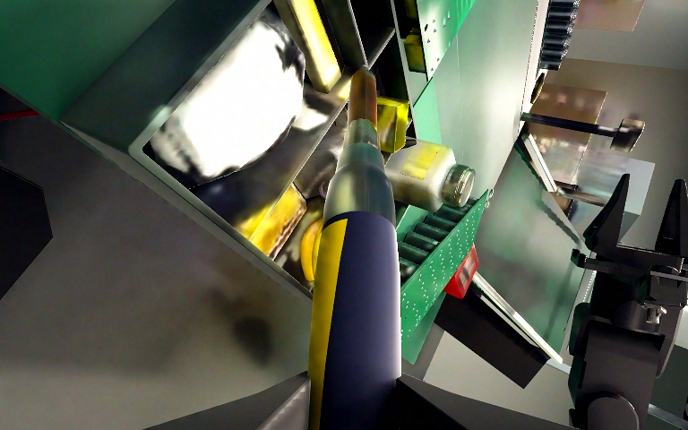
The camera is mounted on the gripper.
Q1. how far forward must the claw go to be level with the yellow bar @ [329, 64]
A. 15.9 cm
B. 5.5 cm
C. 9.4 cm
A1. A. 15.9 cm

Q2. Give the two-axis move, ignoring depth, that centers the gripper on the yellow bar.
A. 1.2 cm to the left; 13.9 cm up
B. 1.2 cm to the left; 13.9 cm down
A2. A. 1.2 cm to the left; 13.9 cm up

